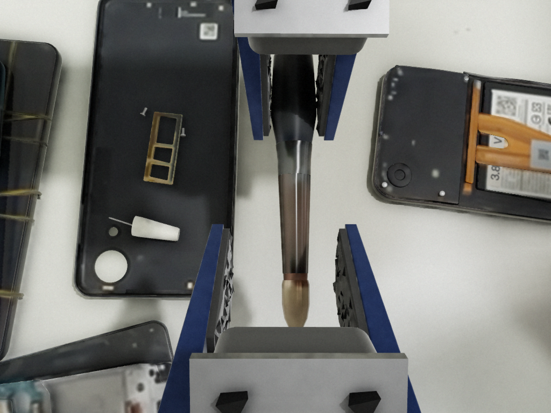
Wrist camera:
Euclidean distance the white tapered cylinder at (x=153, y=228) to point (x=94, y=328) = 58 millimeters
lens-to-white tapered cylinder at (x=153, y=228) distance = 266 millimeters
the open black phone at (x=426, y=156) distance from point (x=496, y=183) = 38 millimeters
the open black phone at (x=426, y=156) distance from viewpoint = 275 millimeters
